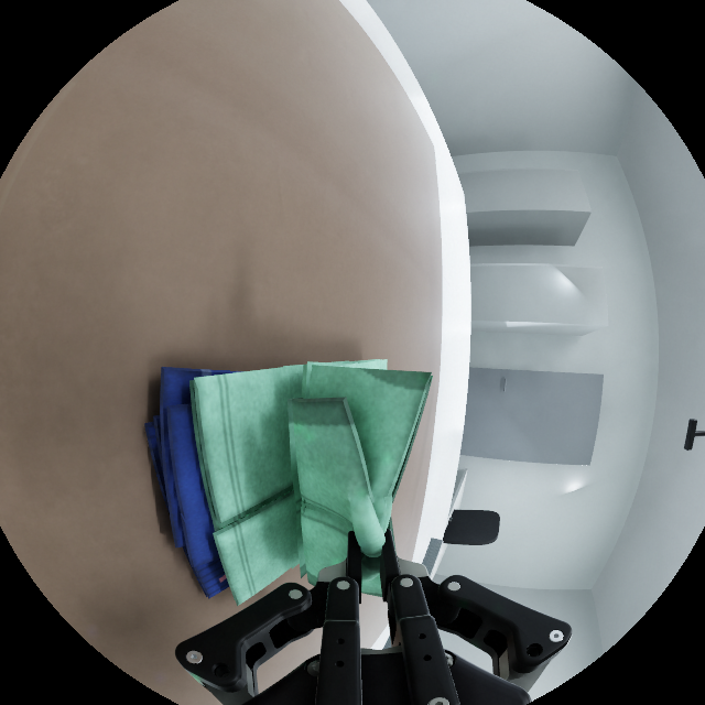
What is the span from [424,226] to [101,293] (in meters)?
0.589

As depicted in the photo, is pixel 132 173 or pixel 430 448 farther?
pixel 430 448

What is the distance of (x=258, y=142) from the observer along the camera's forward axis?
0.157 m

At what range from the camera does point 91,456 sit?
82mm

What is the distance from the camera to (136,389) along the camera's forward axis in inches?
4.24

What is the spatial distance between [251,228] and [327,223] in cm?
9.7

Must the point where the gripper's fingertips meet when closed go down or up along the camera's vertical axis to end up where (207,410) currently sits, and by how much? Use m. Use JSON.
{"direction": "up", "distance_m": 0.074}

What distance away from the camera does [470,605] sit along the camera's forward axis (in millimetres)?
61

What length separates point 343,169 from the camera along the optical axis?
0.259m

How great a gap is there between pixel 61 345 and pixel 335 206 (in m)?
0.260

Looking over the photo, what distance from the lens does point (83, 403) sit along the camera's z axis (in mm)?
81

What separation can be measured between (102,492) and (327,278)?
0.243 meters

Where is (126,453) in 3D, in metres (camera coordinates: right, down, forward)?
(-0.118, 0.053, 0.100)

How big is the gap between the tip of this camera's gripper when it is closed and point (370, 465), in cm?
4.5

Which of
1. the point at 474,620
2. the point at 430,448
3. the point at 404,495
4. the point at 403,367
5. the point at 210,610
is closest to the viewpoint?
the point at 474,620

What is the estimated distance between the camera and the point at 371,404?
0.147m

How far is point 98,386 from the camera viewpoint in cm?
8.9

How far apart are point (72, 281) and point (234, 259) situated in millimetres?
104

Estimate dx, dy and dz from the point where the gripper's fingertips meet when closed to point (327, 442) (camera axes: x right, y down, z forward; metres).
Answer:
(-0.022, -0.056, 0.013)

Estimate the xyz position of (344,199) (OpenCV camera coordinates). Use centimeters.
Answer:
(-0.9, -16.8, 26.5)

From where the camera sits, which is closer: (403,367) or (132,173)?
(132,173)

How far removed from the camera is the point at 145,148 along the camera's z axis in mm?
89

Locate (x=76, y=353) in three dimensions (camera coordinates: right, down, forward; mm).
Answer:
(-128, 0, 79)

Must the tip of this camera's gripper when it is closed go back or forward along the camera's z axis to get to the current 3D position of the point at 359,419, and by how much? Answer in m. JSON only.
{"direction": "forward", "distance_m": 0.026}

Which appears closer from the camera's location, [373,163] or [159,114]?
[159,114]

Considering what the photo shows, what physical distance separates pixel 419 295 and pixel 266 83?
0.431 meters

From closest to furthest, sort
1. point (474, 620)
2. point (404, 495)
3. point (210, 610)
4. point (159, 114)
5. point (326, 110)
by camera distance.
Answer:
point (474, 620) → point (159, 114) → point (210, 610) → point (326, 110) → point (404, 495)
